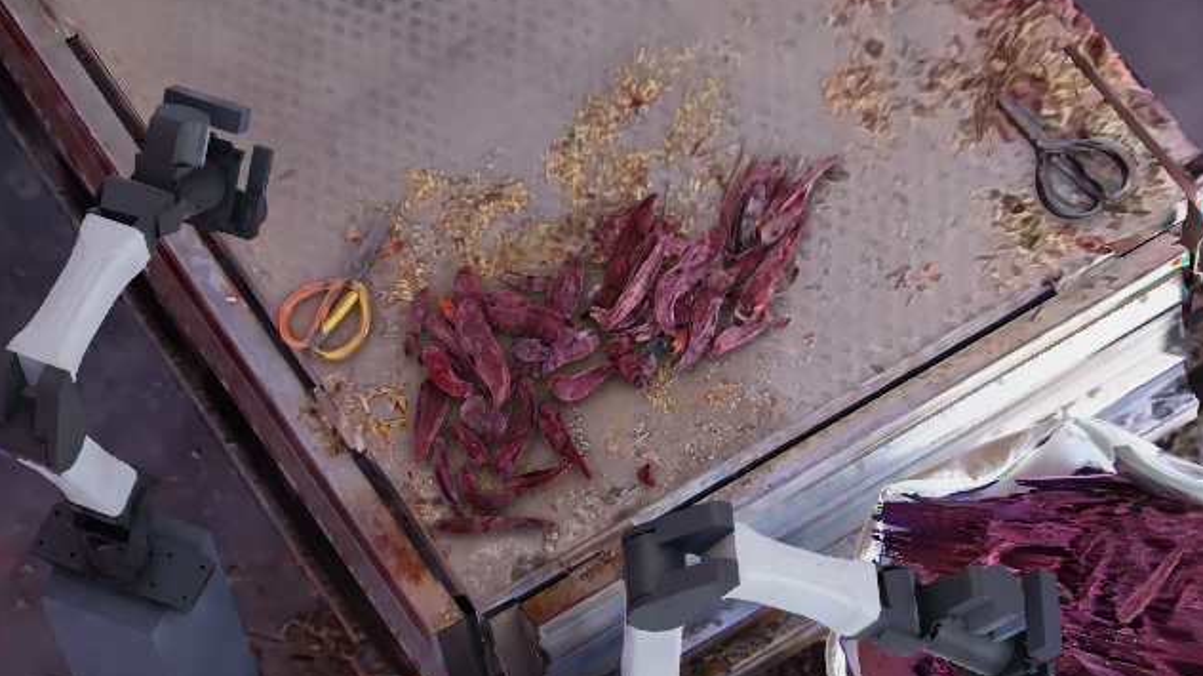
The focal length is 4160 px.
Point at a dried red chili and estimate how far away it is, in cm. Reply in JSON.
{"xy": [640, 229], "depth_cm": 469.5}
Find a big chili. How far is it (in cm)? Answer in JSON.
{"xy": [490, 364], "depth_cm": 461.3}
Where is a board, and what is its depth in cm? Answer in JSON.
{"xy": [202, 282], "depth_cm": 474.3}
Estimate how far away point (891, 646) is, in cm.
415.6
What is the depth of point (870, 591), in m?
4.118
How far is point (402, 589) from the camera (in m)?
4.625
